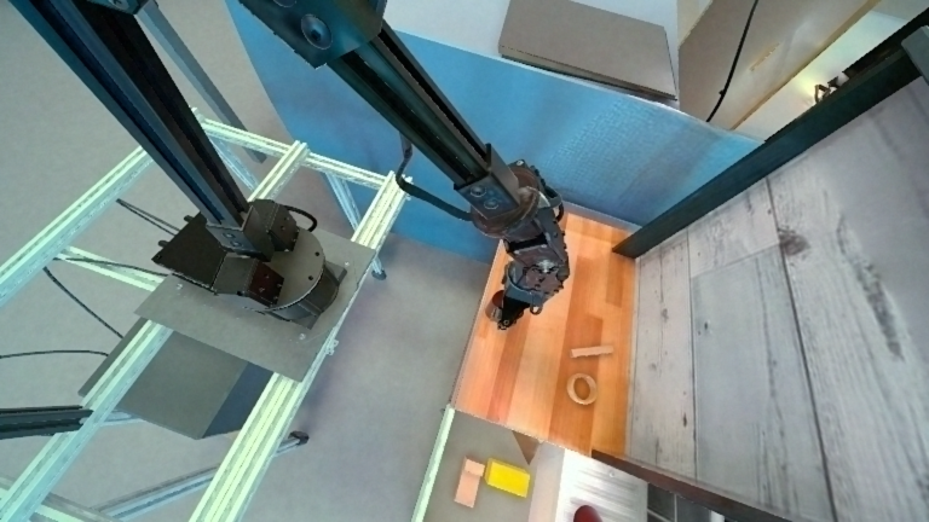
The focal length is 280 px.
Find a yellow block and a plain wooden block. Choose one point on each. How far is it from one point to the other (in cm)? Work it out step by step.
Yellow block: at (495, 475), depth ≈ 42.1 cm
Plain wooden block: at (465, 494), depth ≈ 42.0 cm
Offset in the image plane ≈ 5.3 cm
Depth offset = 42.1 - 42.0 = 0.1 cm
Total distance = √(offset in the image plane² + depth offset²) = √(5.3² + 0.1²) = 5.3 cm
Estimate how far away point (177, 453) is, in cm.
76.8
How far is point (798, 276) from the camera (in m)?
0.26
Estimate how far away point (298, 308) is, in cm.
31.6
